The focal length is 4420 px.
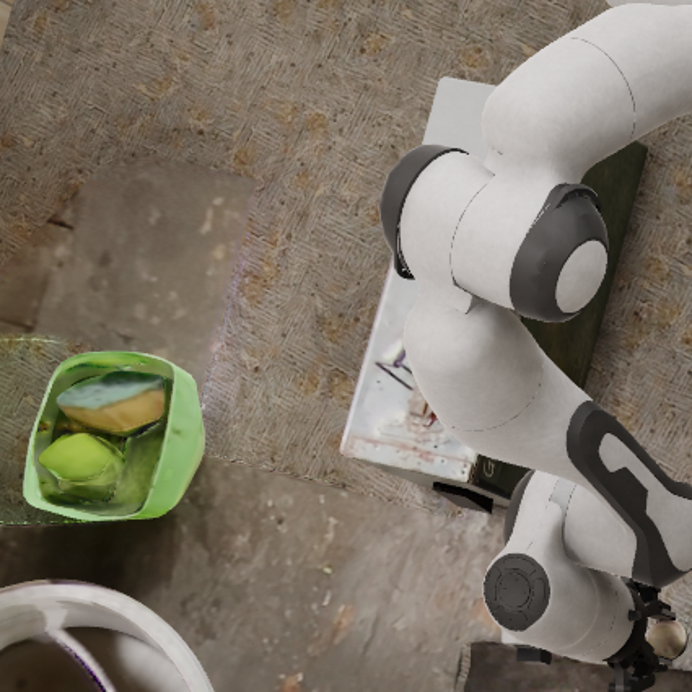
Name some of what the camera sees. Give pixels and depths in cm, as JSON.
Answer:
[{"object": "yellow-green sponge", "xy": [72, 466], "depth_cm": 474.2}]

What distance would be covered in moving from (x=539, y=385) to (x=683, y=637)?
1.757ft

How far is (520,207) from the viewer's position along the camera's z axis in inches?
148.36

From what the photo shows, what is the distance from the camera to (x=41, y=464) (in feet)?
15.625

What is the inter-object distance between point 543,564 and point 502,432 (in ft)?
0.652

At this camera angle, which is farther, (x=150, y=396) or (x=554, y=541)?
(x=150, y=396)

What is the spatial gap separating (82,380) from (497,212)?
1122 mm

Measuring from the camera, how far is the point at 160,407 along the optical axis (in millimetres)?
4702

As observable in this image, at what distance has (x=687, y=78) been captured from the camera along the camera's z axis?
3860 mm

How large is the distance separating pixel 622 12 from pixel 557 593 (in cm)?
54.8

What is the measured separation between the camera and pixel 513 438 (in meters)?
3.900

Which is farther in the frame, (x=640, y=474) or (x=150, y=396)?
(x=150, y=396)

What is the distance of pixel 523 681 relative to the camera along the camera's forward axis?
14.774ft

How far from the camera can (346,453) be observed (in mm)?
4460

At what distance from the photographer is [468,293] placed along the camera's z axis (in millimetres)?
3815

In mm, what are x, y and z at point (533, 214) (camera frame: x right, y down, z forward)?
(159, -112, 3762)

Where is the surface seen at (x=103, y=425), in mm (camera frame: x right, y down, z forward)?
(-260, 85, 4731)
